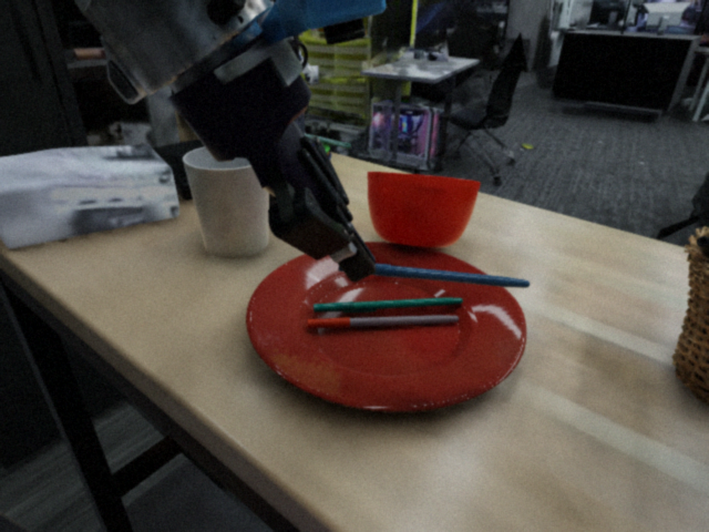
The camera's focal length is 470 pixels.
Has the green pen located at x=421, y=303 got more than 100 centimeters of space between it and the camera? Reply YES or NO. NO.
What is the depth value of the blue pen located at x=468, y=276? No need to be exact. Tell me briefly. Approximately 36 centimeters.
What depth would a depth sensor at the camera report for the point at x=207, y=354? No need to be exact. Tell me briefly. 43 centimeters or so.
How far away from the viewer does the grey pen located at x=379, y=323 sit? No need to be exact. Tell me briefly. Estimated at 45 centimeters.
Camera distance of the point at x=71, y=293? No need to be exact. Tell me briefly. Looks like 50 centimeters.
If I'm looking through this camera, how far away is the red container located at x=429, y=207? No need to be exact. Tell me briefly. I'd say 52 centimeters.
